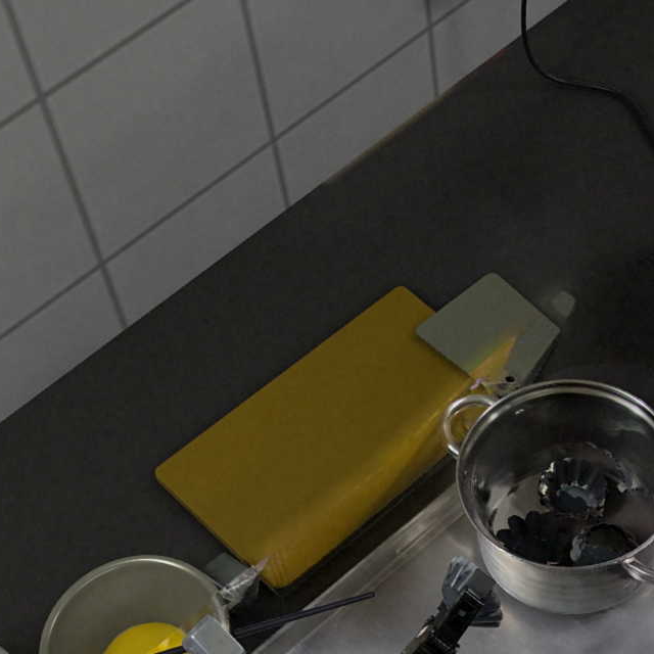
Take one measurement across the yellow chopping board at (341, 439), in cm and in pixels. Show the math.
Actual size: about 30.5 cm
Endpoints: (214, 535), (448, 359)
Apparent size = sqrt((448 - 214)^2 + (535 - 359)^2) = 293 px
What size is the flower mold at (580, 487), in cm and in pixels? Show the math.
Actual size: about 6.0 cm
Endpoints: (540, 482), (603, 490)
Apparent size = sqrt((603 - 540)^2 + (490 - 482)^2) = 64 px
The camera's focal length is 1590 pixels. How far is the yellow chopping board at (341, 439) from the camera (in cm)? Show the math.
Depth = focal length * actual size / apparent size = 1590 * 30.5 / 293 = 165.5 cm
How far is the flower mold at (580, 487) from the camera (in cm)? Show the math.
Depth = focal length * actual size / apparent size = 1590 * 6.0 / 64 = 149.1 cm
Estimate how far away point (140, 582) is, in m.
1.501
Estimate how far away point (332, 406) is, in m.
1.637
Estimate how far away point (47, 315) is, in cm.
166.0
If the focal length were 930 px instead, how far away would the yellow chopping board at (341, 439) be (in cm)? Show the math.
Depth = focal length * actual size / apparent size = 930 * 30.5 / 293 = 96.8 cm
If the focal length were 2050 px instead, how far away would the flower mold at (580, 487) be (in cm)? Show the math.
Depth = focal length * actual size / apparent size = 2050 * 6.0 / 64 = 192.2 cm
